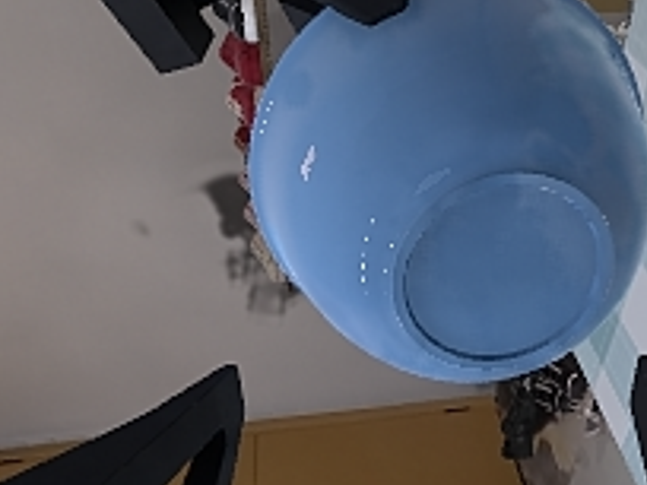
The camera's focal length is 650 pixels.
> In this picture, how far from the camera is the light blue bowl located at x=461, y=144? No need to be exact. Don't use digits.
Eighteen centimetres.
> Quick check: how far is the spot at pixel x=315, y=39 from the light blue bowl located at x=461, y=144? No need to be exact. Don't use digits.
Eight centimetres.
> Out of the spot at pixel x=153, y=20 and the spot at pixel x=493, y=356, which is closer in?
The spot at pixel x=493, y=356.
> need distance the spot at pixel x=318, y=204 to the spot at pixel x=493, y=356
No need to be exact. Don't use digits.
Eight centimetres.
